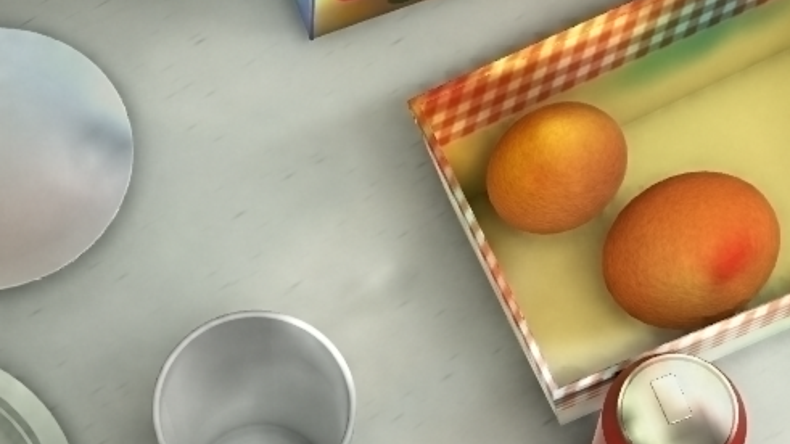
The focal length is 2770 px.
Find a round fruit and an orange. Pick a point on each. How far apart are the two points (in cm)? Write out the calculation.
Round fruit: at (588, 158), depth ≈ 132.5 cm
Orange: at (691, 263), depth ≈ 131.0 cm
Difference across the image ≈ 6.9 cm
Depth difference = 132.5 - 131.0 = 1.5 cm
Straight-line distance = sqrt(difference across the image^2 + depth difference^2) = sqrt(6.9^2 + 1.5^2) = 7.1 cm
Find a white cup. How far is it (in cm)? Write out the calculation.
Pixel: (238, 385)
Edge pixels: (151, 400), (356, 400)
Span in pixels = 356 - 151 = 205 px
Physical span ≈ 8.8 cm
Depth = focal length * physical span / span in pixels = 2770 * 8.8 / 205 = 118.9 cm
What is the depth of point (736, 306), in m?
1.340
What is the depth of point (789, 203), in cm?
141.6
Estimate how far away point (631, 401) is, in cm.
124.4
